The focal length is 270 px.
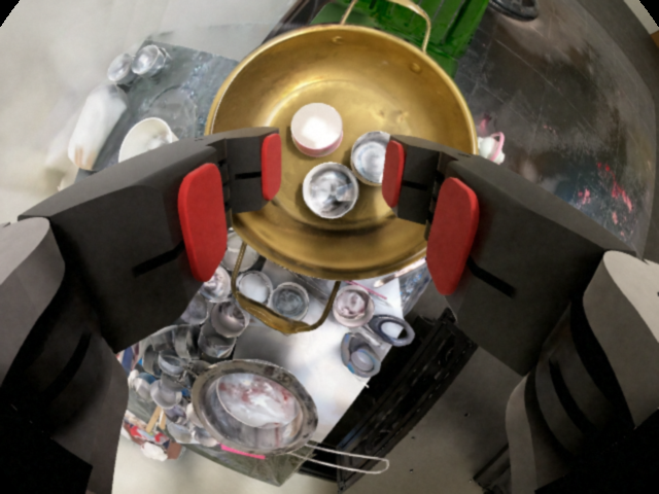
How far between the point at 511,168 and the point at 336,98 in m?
0.88

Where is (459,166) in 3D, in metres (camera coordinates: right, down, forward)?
(0.042, -0.026, 0.079)

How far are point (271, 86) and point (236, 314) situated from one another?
23.5 centimetres

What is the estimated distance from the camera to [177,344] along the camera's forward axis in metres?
0.25

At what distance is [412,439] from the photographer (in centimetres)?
44.2

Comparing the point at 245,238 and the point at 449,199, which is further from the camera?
the point at 245,238

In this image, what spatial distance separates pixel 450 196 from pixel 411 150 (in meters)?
0.05

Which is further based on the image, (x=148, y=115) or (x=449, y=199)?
(x=148, y=115)

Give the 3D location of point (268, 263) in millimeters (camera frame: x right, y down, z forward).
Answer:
(-65, 18, 285)

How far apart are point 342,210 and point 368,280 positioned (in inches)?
4.00

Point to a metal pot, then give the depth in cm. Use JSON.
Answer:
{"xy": [246, 437], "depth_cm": 26.5}

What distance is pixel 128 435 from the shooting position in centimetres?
46.7

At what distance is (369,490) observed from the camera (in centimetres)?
45.7

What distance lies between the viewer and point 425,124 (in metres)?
0.21

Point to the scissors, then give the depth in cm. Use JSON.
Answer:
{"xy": [357, 333], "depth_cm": 28.8}

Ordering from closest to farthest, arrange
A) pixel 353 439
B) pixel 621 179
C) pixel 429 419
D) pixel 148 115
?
pixel 148 115 < pixel 429 419 < pixel 353 439 < pixel 621 179

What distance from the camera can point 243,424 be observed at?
28.4 cm

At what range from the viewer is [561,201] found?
61 millimetres

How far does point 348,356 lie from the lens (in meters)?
0.29
